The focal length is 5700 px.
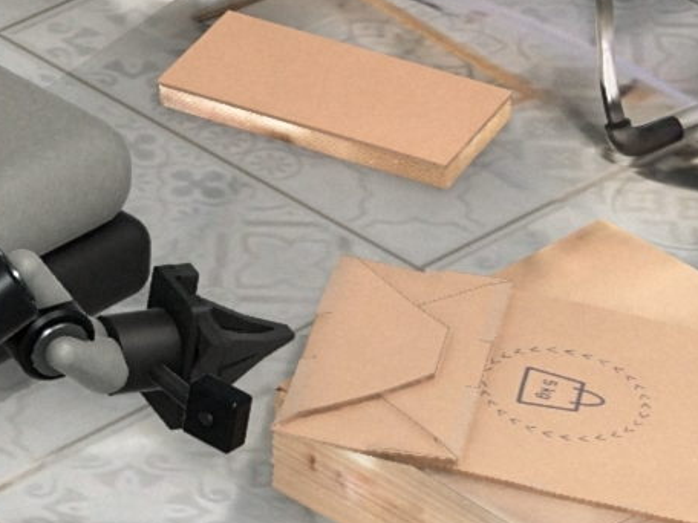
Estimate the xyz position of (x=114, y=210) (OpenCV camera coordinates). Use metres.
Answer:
(-0.178, -0.039, 4.325)

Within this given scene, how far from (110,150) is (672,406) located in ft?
1.528

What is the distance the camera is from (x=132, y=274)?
14.296 ft

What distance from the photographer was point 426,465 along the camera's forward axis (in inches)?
162.83

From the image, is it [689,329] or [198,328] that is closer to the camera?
[198,328]

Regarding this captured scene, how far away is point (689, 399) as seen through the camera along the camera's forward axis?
4.262 meters

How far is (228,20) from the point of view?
15.824 ft

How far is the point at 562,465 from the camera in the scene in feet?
13.635

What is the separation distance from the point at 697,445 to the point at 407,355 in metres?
0.225

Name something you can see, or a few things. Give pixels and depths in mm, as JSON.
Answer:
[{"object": "brown paper bag", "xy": [672, 425], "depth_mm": 4224}, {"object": "light brown cardboard", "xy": [293, 66], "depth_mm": 4762}]

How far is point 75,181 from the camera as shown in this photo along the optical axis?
4.279 meters

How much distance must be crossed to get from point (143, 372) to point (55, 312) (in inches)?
3.61

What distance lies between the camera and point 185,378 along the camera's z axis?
398.1cm

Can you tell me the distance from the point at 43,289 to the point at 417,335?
44.3cm

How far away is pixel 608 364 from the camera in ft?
14.066

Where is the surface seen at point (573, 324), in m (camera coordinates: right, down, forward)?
(0.170, 0.048, 4.330)
